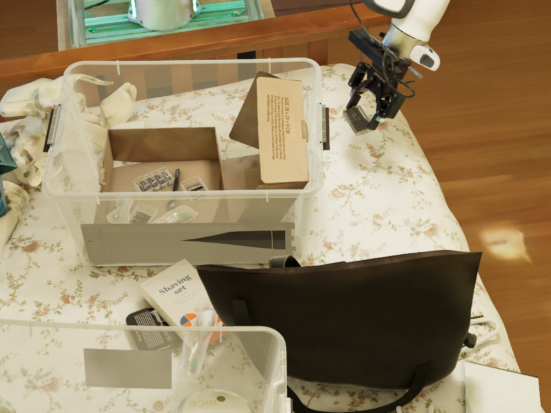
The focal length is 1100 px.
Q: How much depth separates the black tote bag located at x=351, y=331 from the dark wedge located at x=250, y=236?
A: 0.29m behind.
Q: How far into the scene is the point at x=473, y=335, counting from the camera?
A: Roughly 2.00m.
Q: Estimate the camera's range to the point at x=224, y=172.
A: Its depth is about 2.47m.
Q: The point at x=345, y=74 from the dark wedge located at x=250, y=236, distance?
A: Around 0.67m.
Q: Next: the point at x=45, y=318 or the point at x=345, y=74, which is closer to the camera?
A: The point at x=45, y=318, I think.
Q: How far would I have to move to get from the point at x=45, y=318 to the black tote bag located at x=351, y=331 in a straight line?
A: They're about 0.65m apart.
